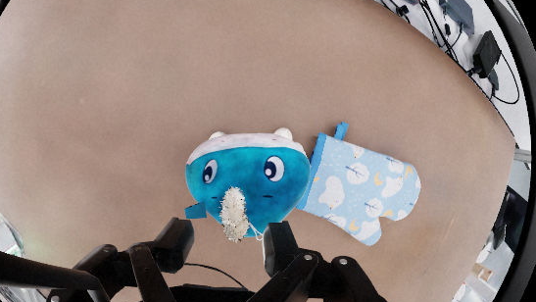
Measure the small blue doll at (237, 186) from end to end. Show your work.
True size ≈ 12.5 cm
Opposite edges: (189, 189), (309, 182)
Size in the image = √((309 - 189)² + (189 - 182)²) = 120 px
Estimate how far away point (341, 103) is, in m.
0.353
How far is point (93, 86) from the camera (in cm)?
36.3
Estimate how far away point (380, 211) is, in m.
0.340
